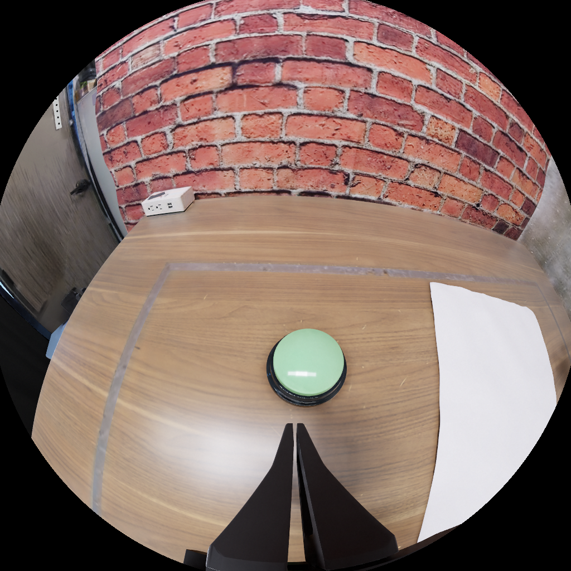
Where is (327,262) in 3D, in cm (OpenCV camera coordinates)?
(6.8, -3.8, 32.9)

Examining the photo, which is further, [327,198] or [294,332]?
[327,198]

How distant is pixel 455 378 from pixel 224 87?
675mm

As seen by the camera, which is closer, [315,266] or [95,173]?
[315,266]

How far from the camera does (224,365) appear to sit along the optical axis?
0.716 ft

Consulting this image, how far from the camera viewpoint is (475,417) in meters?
0.14

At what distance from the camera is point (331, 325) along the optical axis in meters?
0.25

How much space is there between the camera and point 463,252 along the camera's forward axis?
0.36 meters

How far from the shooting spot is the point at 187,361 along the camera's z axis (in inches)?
8.62

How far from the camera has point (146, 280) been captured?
0.31 metres

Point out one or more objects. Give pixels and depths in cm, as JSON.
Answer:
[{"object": "green button", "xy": [306, 371], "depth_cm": 17.5}, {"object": "white box", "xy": [180, 200], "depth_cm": 43.5}]

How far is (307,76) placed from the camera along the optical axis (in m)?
0.26

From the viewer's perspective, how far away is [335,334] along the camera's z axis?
244 millimetres

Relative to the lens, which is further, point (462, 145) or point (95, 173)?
point (95, 173)

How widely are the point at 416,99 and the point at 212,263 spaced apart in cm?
57.4

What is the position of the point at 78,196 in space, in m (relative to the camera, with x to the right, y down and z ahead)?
(-1.587, -0.686, 0.871)

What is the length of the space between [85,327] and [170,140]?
479 millimetres

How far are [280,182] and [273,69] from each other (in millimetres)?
290
